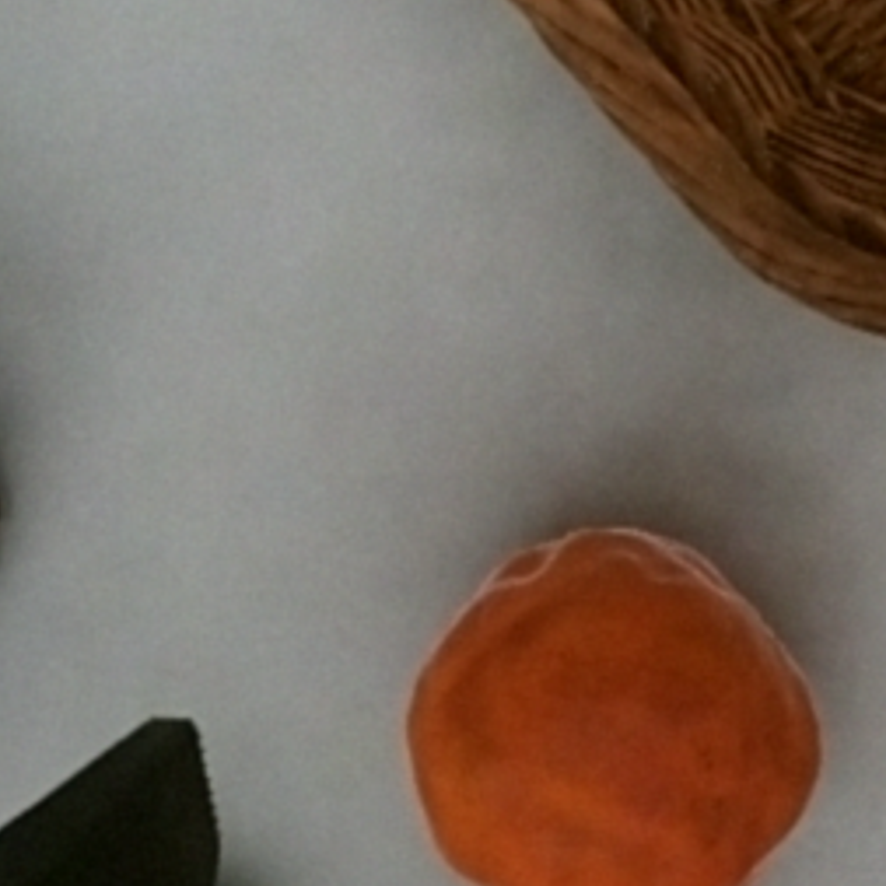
The breadth of the orange tangerine is about 2.6 inches.
